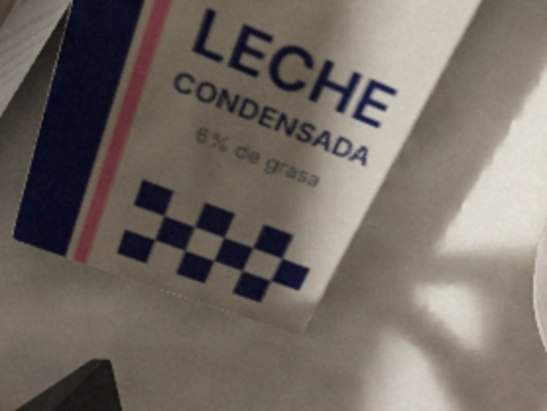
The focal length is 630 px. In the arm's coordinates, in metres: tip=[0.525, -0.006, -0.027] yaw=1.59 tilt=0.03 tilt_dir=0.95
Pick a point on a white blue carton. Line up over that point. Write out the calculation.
White blue carton: pixel (227, 136)
Going straight down, the gripper lands at: (360, 195)
Gap right in the image ≈ -0.024 m
Gap up in the image ≈ 0.035 m
Image right, in the arm's axes = (cos(yaw), sin(yaw)) = (cos(1.59), sin(1.59)) = (-0.019, 1.000)
Image up, in the arm's axes = (-sin(yaw), cos(yaw)) = (-1.000, -0.019)
Move = gap right * image right + gap up * image up = -0.024 * (-0.019, 1.000) + 0.035 * (-1.000, -0.019) = (-0.035, -0.025) m
Target = tip + move = (0.525, -0.006) + (-0.035, -0.025) = (0.490, -0.031) m
Distance to move = sqrt((-0.035)^2 + (-0.025)^2) = 0.043 m
Lined up before the move (within 0.02 m)? 0.043 >= 0.02, so no
